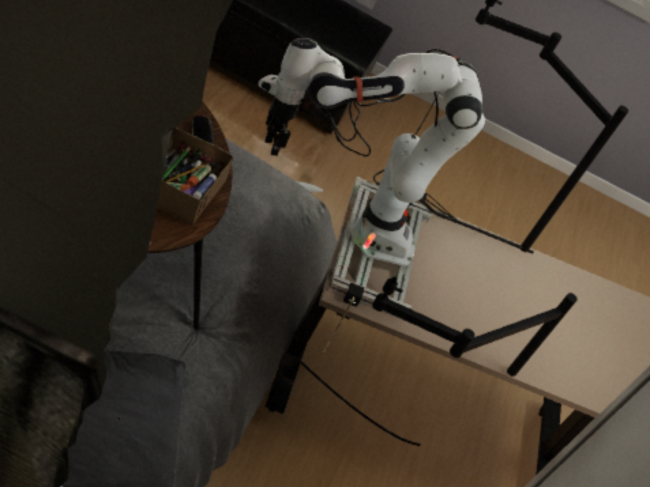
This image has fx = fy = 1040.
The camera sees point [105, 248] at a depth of 1.36 m.
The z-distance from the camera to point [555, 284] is 3.64 m.
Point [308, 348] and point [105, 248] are 2.75 m apart.
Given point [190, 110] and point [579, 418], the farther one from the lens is point [579, 418].
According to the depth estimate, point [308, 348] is 4.07 m from the camera.
